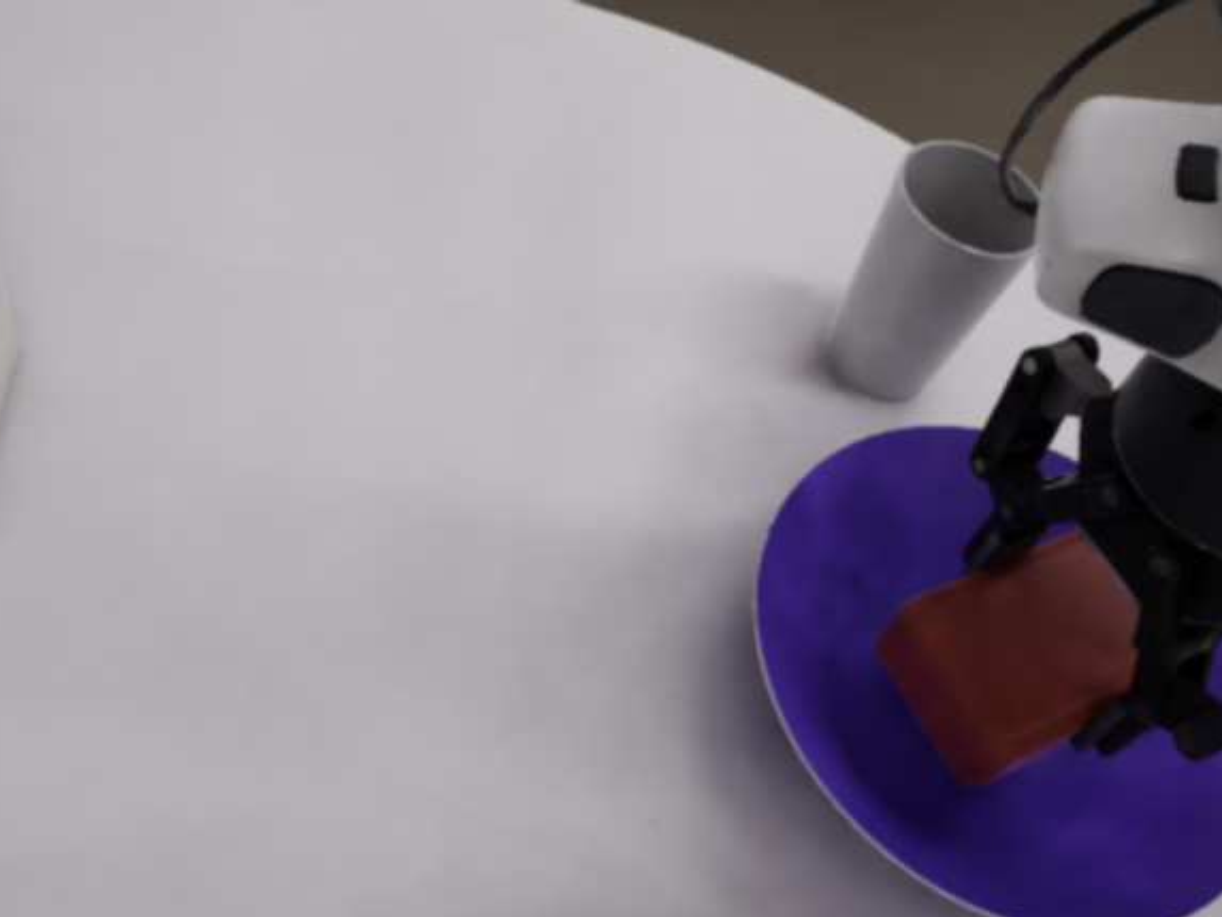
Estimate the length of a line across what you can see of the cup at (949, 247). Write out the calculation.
True size ~ 11.4 cm
Edge pixels: (883, 402), (990, 153)
Apparent size = sqrt((990 - 883)**2 + (402 - 153)**2) = 271 px
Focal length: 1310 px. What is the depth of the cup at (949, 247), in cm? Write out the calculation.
Distance from the camera = focal length * true size / apparent size = 1310 * 11.4 / 271 = 55.1 cm
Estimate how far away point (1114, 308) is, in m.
0.309
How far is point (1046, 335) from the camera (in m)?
0.647
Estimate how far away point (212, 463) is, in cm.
48.3
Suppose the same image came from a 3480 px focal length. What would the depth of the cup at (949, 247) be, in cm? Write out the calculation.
Distance from the camera = focal length * true size / apparent size = 3480 * 11.4 / 271 = 146.4 cm
